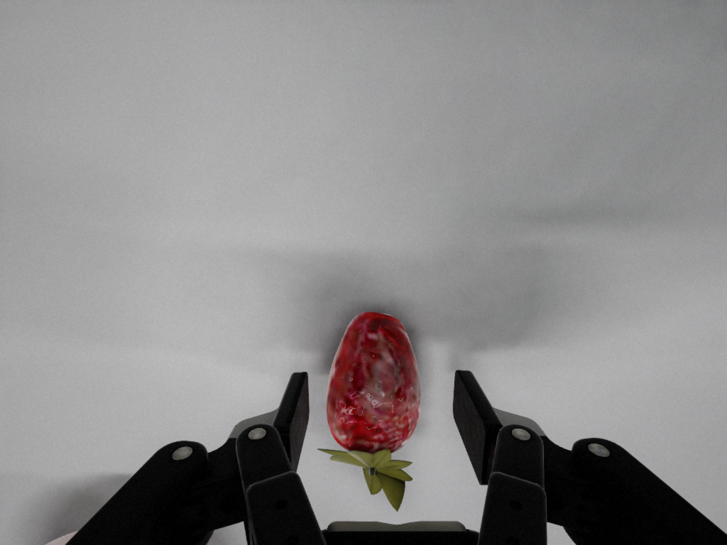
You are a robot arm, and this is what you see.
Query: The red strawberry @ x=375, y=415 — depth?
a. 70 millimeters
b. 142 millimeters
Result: b
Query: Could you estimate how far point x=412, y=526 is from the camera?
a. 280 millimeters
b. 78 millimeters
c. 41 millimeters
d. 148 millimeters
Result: b
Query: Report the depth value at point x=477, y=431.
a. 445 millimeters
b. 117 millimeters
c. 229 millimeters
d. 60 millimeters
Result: b
